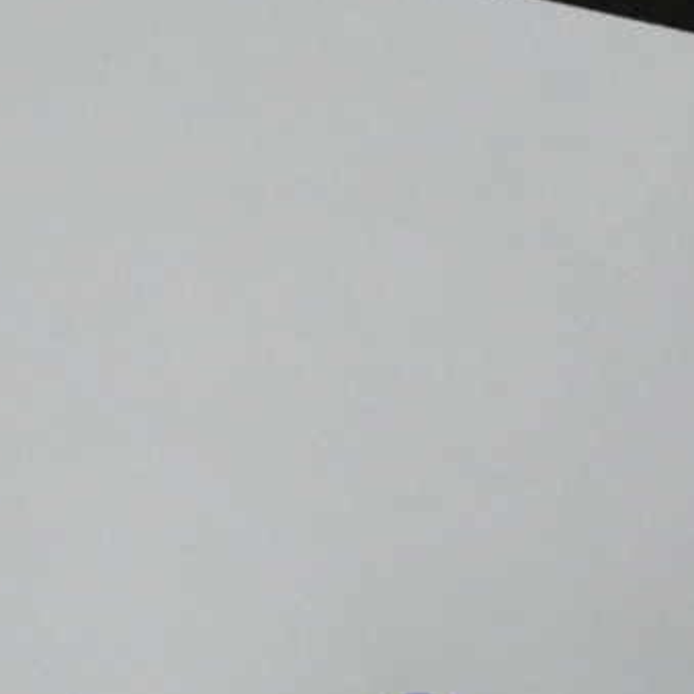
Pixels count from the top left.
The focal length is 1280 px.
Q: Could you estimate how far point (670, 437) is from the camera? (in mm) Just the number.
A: 276
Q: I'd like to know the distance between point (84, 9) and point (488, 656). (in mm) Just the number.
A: 179
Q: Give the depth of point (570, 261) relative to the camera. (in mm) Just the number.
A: 290
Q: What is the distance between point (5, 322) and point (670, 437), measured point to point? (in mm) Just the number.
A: 150
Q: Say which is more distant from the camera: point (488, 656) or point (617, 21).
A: point (617, 21)
